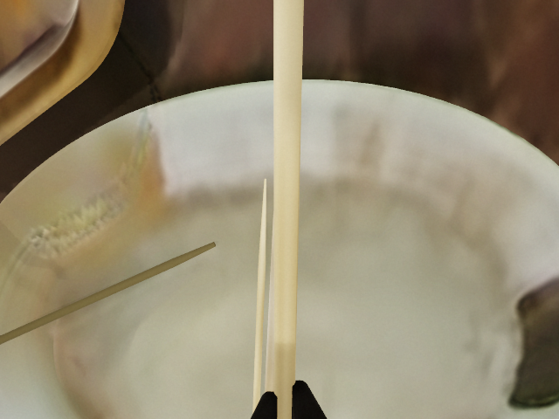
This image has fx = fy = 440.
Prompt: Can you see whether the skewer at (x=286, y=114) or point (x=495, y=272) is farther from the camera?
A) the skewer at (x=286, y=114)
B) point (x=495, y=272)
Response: B

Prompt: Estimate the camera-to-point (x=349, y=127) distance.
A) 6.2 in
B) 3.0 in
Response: A

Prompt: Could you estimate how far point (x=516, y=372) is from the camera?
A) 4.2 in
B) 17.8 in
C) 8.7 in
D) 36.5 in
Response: C

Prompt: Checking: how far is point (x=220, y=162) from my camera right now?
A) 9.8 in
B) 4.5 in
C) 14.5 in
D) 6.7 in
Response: D

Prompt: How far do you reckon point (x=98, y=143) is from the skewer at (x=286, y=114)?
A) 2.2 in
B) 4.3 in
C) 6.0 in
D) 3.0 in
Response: B

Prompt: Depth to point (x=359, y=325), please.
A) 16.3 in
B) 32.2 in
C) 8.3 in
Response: C

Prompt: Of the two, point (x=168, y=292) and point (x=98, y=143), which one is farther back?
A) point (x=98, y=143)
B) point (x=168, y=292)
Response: B

